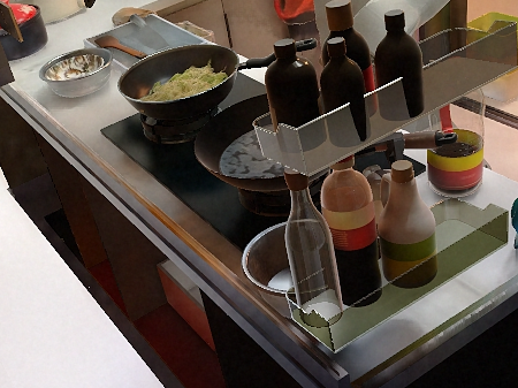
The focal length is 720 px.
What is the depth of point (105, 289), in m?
2.460
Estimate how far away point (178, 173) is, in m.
1.659
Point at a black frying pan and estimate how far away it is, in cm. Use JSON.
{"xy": [172, 58], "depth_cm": 191.3}
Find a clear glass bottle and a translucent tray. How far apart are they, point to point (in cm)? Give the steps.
Clear glass bottle: pixel (311, 259), depth ≈ 100.0 cm
Translucent tray: pixel (464, 56), depth ≈ 90.6 cm
Difference in the image plane ≈ 31.8 cm
Depth difference = 100.0 − 90.6 = 9.4 cm
Total distance = √(difference in the image plane² + depth difference²) = √(31.8² + 9.4²) = 33.2 cm
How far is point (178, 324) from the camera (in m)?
2.257
